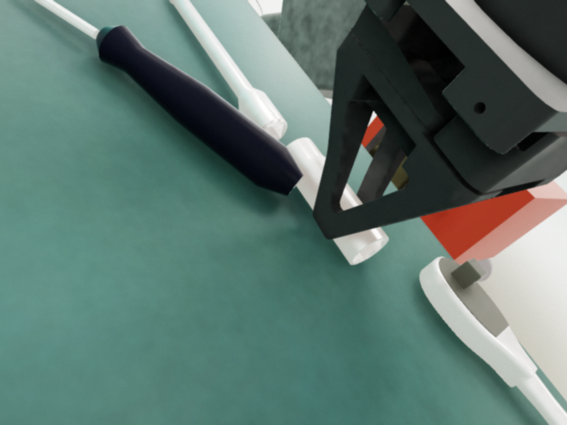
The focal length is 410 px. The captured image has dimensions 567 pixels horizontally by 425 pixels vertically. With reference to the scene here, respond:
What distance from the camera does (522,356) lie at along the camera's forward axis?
17.6cm

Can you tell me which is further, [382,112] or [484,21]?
[382,112]

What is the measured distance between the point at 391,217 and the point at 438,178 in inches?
1.14

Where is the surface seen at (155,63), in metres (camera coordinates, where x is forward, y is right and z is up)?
(0.173, -0.055, 0.064)

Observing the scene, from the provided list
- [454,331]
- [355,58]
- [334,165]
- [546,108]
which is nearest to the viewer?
[546,108]

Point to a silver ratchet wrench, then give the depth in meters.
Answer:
(504,350), 0.174 meters

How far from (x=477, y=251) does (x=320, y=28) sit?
1147 mm

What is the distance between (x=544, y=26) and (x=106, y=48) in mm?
160

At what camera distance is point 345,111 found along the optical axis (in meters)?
0.142

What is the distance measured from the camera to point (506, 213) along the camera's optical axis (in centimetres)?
129.3

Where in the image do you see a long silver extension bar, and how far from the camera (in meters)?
(236, 80), 0.221 meters

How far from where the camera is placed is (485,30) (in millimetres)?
92

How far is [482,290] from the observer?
0.197 metres

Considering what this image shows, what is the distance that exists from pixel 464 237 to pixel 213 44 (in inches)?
53.03

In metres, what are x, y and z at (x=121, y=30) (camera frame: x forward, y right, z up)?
(0.174, -0.069, 0.078)

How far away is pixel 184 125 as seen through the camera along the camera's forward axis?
17.5cm

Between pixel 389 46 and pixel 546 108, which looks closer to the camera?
pixel 546 108

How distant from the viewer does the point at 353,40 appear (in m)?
0.127

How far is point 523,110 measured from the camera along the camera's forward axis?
0.081 m
